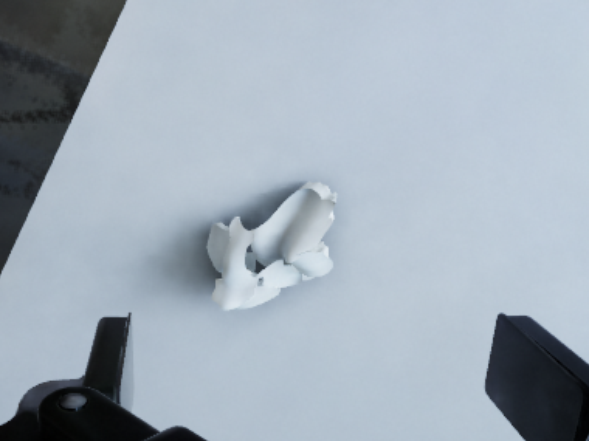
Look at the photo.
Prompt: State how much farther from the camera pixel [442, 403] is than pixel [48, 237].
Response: 0.047 m

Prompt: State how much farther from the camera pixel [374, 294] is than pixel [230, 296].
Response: 0.041 m

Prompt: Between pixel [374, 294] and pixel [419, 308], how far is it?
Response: 0.021 m

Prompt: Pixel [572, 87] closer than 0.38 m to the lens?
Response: yes

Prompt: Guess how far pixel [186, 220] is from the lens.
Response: 0.269 m

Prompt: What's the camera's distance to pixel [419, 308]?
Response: 0.294 m

